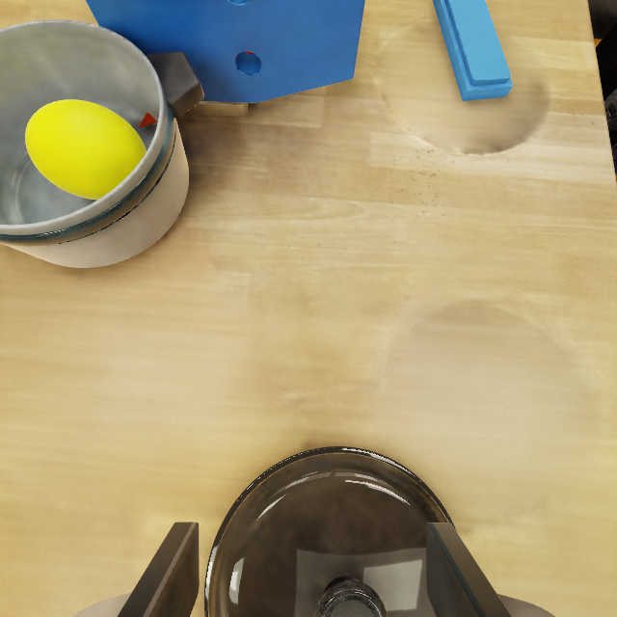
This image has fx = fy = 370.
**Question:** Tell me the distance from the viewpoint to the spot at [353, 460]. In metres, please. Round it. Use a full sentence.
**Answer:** The spot at [353, 460] lies at roughly 0.18 m from the camera.

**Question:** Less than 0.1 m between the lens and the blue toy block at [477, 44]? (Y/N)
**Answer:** N

